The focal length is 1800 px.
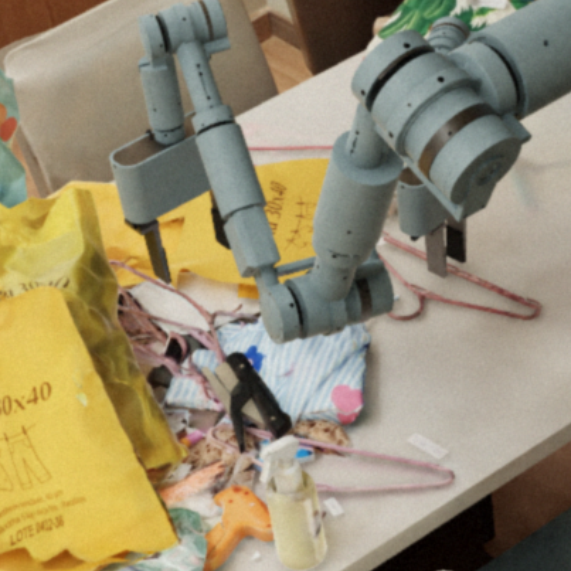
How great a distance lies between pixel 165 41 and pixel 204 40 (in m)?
0.046

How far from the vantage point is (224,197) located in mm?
1996

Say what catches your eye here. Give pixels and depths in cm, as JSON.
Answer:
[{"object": "spray bottle", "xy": [295, 513], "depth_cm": 201.9}, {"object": "dusty pink hanger", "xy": [499, 312], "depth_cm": 238.7}]

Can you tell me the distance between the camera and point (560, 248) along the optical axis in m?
2.483

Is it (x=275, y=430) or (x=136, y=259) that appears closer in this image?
(x=275, y=430)

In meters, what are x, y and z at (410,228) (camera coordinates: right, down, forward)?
(0.162, -0.074, 2.345)

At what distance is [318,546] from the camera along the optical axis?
2.061 meters

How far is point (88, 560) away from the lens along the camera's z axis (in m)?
2.030

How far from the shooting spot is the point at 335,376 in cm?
226.7

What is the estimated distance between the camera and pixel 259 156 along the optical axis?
2775mm

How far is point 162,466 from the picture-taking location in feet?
7.153

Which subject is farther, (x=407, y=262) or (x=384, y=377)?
(x=407, y=262)

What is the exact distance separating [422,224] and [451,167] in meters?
0.716

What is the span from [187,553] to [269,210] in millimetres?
664

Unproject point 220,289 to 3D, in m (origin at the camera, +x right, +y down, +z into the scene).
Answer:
(-0.089, 0.006, 2.449)

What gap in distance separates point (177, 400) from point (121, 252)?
36.6cm

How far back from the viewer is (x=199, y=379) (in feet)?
7.547

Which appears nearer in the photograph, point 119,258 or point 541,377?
point 541,377
